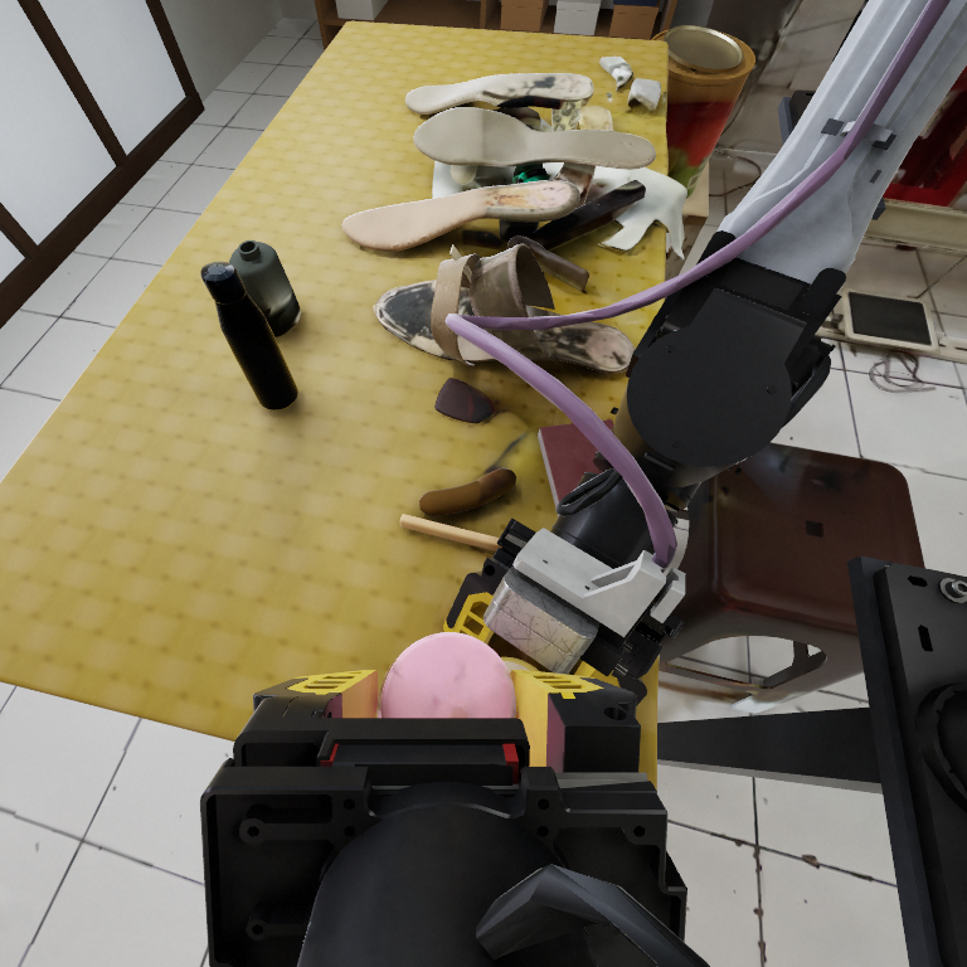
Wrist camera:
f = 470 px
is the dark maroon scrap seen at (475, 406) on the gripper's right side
Yes.
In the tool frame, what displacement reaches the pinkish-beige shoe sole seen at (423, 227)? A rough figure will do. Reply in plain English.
Go 2 centimetres left, 31 centimetres up and 31 centimetres forward.
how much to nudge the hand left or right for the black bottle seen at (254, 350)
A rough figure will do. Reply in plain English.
Something like 14 centimetres left.
